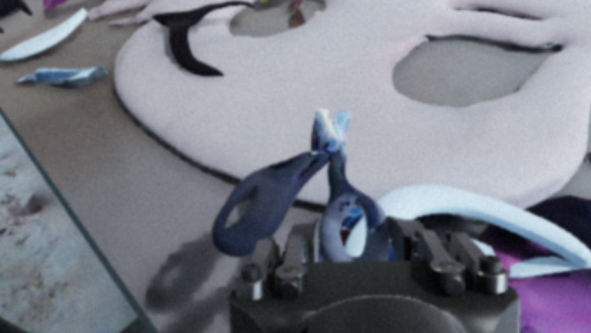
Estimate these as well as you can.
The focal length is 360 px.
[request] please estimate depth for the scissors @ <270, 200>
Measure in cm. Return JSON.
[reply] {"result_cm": 23.8}
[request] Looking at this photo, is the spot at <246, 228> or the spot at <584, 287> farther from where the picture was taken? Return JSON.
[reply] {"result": "spot at <584, 287>"}
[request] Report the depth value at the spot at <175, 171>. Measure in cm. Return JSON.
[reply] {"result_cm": 44.7}
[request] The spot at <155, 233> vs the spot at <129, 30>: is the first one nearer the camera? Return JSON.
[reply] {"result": true}
